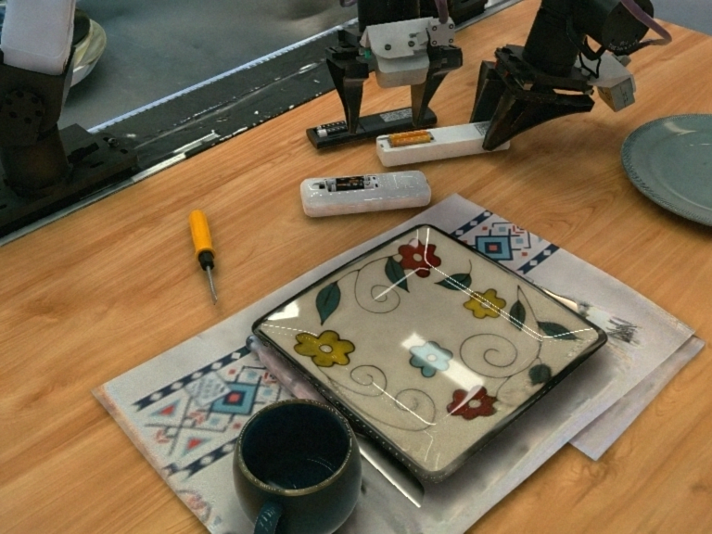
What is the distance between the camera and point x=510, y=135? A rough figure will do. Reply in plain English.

From the viewpoint of this photo, point x=510, y=135 is 35 inches away.

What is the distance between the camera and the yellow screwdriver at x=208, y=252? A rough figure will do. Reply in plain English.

From the viewpoint of this photo, the yellow screwdriver at x=208, y=252 is 29 inches away.

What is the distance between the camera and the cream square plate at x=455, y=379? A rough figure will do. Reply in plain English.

From the viewpoint of this photo, the cream square plate at x=455, y=379 is 25 inches away.

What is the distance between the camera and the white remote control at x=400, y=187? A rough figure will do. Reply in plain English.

From the viewpoint of this photo, the white remote control at x=400, y=187 is 32 inches away.

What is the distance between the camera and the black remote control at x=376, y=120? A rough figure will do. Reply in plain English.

From the viewpoint of this photo, the black remote control at x=376, y=120 is 37 inches away.

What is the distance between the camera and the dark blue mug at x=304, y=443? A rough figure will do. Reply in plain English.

From the viewpoint of this photo, the dark blue mug at x=304, y=443 is 23 inches away.

